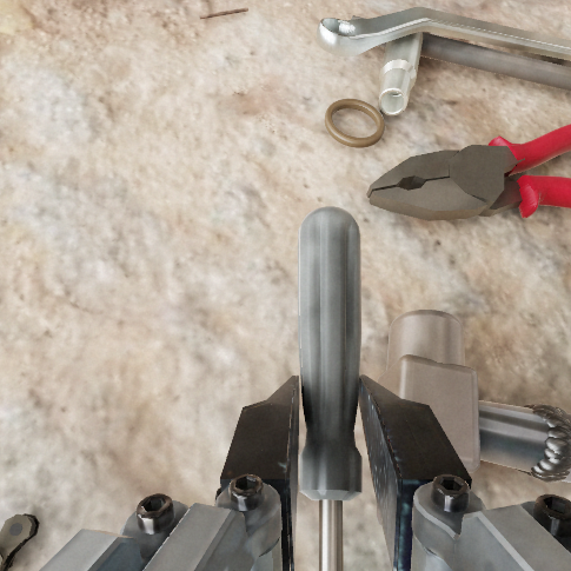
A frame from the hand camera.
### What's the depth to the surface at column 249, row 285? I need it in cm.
18.9 cm

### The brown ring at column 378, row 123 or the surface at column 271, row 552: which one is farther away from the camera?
the brown ring at column 378, row 123

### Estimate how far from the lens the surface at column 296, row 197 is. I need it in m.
0.218 m

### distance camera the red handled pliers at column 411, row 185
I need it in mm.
221 mm

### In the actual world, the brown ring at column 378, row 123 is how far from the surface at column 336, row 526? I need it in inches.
8.3 in

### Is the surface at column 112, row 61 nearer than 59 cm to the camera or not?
yep

